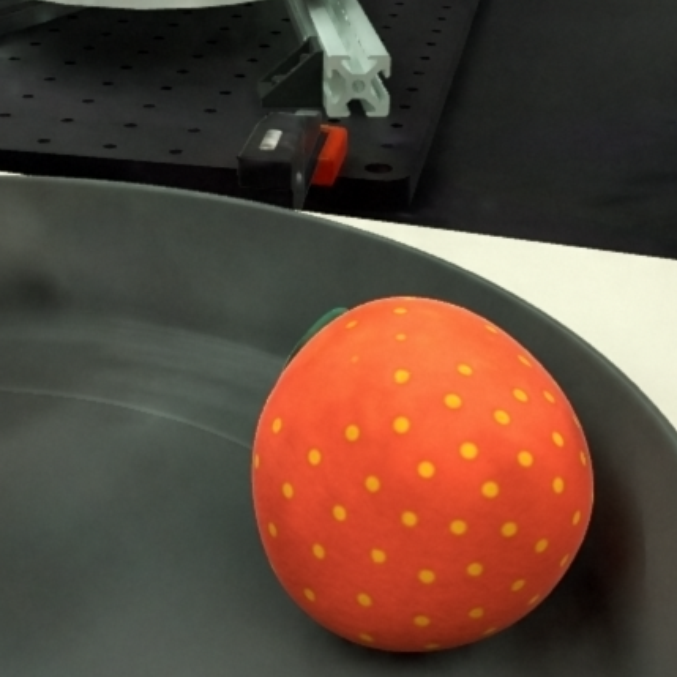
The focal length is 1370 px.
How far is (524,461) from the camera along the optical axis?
0.583 feet

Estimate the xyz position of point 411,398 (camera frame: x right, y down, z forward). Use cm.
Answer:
(1.0, 0.8, 18.1)

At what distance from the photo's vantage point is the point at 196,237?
28.4cm

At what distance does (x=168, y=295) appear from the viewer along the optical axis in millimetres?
287

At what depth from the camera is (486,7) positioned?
78.8 centimetres

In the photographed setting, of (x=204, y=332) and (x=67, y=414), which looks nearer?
(x=67, y=414)

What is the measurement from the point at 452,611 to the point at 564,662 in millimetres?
26

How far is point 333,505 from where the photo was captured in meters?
0.183

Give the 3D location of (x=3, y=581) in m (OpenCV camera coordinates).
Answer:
(-0.052, 0.038, 0.217)

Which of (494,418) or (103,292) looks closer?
(494,418)

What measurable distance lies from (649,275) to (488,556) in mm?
182

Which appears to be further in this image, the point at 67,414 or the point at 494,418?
the point at 67,414

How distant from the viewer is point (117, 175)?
514mm

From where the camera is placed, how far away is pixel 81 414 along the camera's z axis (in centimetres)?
26.3

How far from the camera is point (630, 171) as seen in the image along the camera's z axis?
548 mm

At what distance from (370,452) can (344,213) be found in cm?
32.6

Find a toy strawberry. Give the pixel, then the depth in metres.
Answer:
(377, 428), 0.181 metres

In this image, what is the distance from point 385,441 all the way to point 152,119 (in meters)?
0.394
